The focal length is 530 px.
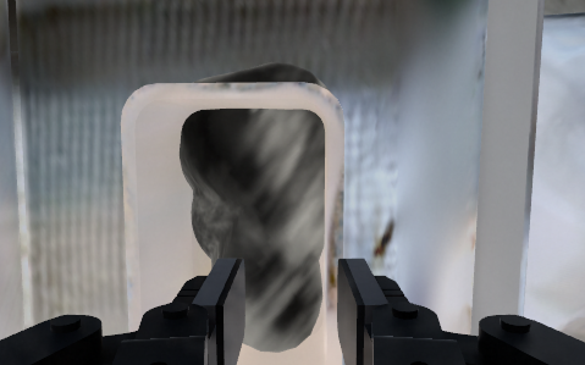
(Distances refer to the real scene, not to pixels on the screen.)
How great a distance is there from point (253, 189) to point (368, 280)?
4.79 inches

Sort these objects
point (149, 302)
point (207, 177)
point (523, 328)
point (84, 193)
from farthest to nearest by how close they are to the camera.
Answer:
point (84, 193), point (207, 177), point (149, 302), point (523, 328)

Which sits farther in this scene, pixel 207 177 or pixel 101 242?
pixel 101 242

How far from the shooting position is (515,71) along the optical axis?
19.4 cm

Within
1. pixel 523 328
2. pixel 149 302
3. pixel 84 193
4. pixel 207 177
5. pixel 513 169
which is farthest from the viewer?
pixel 84 193

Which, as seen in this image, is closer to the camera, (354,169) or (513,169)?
(513,169)

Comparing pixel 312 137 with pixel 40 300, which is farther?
pixel 40 300

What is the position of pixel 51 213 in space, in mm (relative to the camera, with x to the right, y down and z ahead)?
(-128, 16, 280)

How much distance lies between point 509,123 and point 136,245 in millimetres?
153

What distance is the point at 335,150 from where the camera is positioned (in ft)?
0.640

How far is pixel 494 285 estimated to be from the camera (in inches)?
8.56

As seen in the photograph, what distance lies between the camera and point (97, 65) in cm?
26.6

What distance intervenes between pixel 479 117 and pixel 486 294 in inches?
3.19

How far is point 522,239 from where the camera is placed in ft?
0.598

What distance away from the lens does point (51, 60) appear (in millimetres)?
269

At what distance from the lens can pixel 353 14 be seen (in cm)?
24.8

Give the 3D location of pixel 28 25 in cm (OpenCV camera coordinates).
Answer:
(-13.5, -8.1, 26.8)

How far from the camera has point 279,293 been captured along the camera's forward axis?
0.757 feet

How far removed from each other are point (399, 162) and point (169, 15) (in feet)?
0.441

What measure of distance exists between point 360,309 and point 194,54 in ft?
0.615

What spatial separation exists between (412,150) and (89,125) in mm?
164

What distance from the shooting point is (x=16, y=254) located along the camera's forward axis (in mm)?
280

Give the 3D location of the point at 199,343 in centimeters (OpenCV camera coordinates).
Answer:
(-1.3, 2.3, 7.6)
